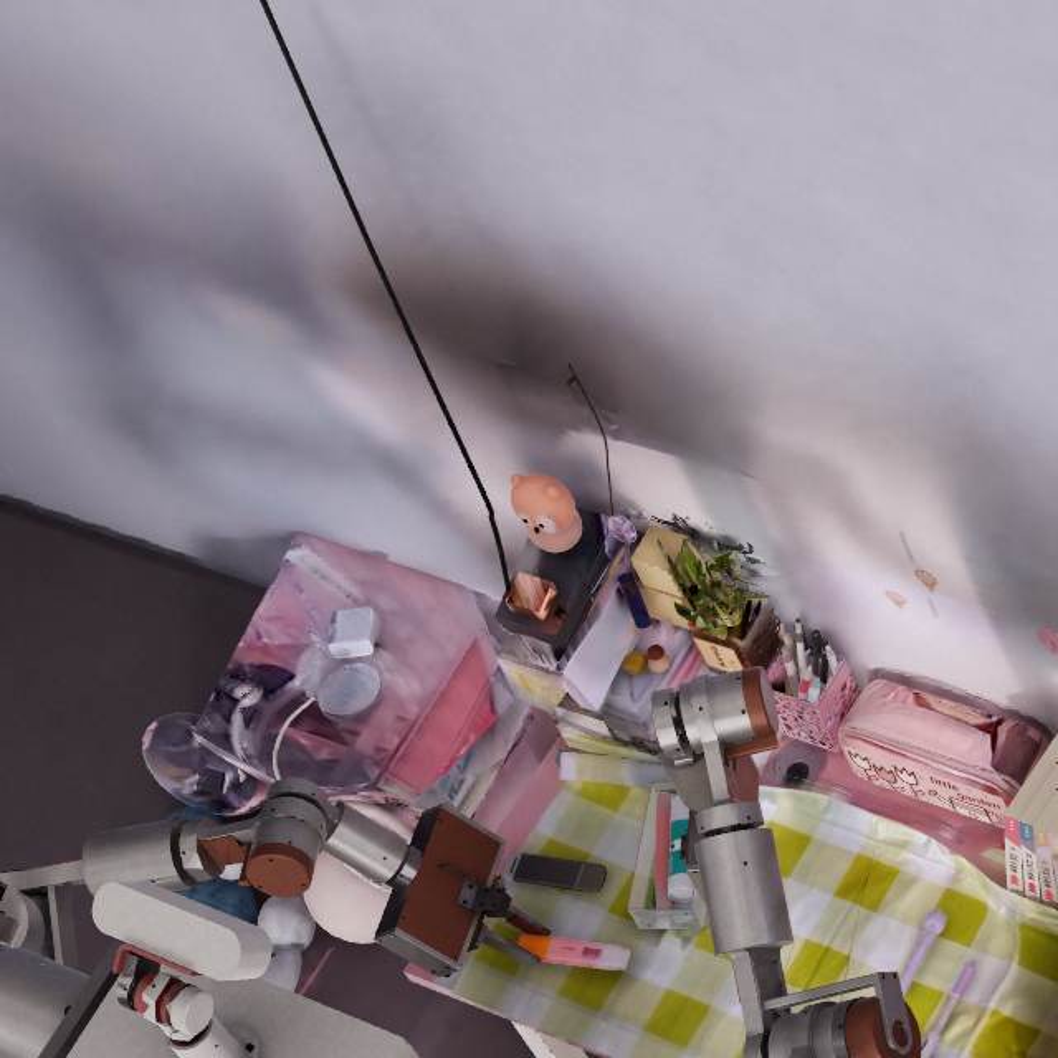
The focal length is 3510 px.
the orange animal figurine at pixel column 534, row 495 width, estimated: 0.2 feet
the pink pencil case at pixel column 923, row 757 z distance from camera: 11.6 feet
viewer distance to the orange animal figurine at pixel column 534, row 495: 11.6 feet
